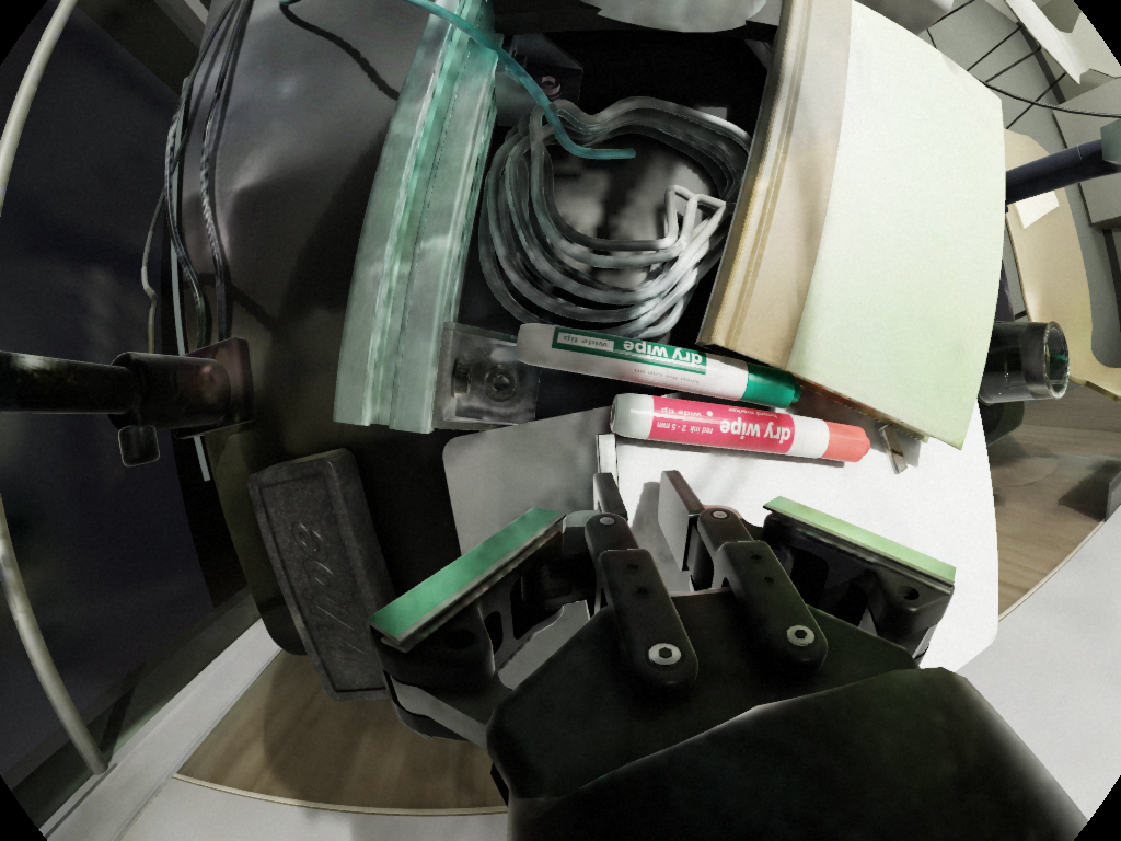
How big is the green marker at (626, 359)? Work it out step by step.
True size ≈ 9.3 cm
Edges: (516, 340), (747, 380)
Apparent size = √((747 - 516)² + (380 - 340)²) = 234 px
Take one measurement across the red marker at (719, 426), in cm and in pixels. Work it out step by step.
True size ≈ 1.7 cm
Edges: (717, 447), (722, 405)
Apparent size = √((722 - 717)² + (447 - 405)²) = 42 px
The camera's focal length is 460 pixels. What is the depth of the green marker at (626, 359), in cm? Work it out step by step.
Depth = focal length · true size / apparent size = 460 · 9.3 / 234 = 18.3 cm
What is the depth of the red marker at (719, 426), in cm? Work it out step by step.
Depth = focal length · true size / apparent size = 460 · 1.7 / 42 = 18.6 cm
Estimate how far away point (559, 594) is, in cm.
11.7
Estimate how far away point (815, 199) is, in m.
0.151
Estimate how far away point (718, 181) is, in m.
0.211
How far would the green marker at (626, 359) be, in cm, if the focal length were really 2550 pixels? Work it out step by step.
Depth = focal length · true size / apparent size = 2550 · 9.3 / 234 = 101.3 cm
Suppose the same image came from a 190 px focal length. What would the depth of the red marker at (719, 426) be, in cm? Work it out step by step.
Depth = focal length · true size / apparent size = 190 · 1.7 / 42 = 7.7 cm
